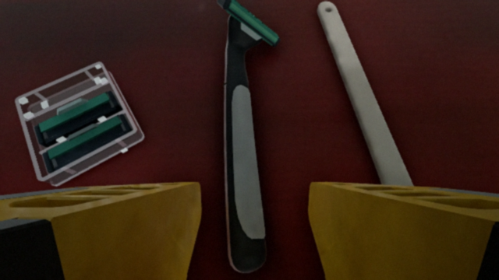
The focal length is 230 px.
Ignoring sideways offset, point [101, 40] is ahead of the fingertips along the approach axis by 0.08 meters.
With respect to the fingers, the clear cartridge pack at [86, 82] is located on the left.
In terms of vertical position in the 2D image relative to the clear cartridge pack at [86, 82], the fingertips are further down.
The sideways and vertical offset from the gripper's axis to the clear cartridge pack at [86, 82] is 0.09 meters left and 0.04 meters up.
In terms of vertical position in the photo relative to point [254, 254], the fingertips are further up.
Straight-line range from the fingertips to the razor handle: 0.02 meters.
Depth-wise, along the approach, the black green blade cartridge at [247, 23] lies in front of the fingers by 0.05 meters.
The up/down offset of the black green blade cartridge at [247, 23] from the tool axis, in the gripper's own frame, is 0.07 meters up.
